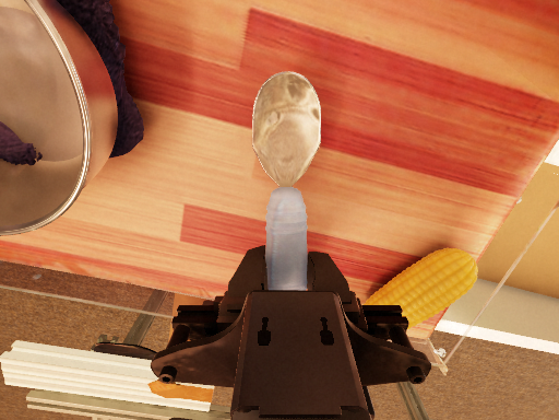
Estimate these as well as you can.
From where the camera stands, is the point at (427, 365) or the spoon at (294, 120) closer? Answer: the point at (427, 365)
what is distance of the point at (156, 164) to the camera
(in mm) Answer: 176 mm
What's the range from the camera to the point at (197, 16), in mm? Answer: 145 mm
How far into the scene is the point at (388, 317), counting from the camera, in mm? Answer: 115 mm
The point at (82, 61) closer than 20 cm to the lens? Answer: yes
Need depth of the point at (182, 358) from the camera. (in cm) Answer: 9.6 cm
